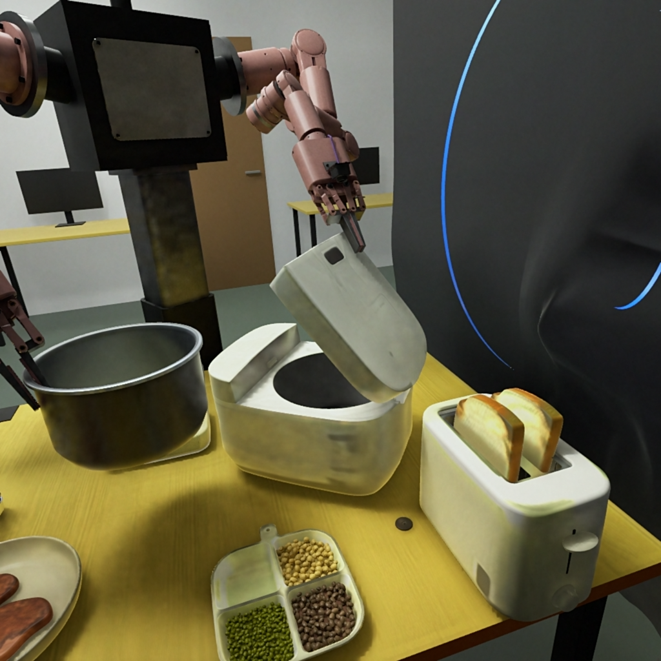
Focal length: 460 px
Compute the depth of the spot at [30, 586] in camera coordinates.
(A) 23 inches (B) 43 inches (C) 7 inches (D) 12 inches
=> (A)
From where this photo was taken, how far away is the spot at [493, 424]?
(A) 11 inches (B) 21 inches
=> (B)
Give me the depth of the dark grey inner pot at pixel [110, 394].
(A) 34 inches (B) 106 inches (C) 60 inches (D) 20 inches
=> (D)
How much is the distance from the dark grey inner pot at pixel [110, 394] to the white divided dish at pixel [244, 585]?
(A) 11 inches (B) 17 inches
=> (A)
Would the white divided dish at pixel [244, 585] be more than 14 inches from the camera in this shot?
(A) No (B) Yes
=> (B)
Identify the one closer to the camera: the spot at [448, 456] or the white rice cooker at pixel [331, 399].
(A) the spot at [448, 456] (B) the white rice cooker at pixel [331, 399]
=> (A)
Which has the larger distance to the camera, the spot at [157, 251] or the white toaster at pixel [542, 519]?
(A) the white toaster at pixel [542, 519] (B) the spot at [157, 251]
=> (B)
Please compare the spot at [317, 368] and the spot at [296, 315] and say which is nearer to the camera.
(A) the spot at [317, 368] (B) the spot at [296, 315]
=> (B)
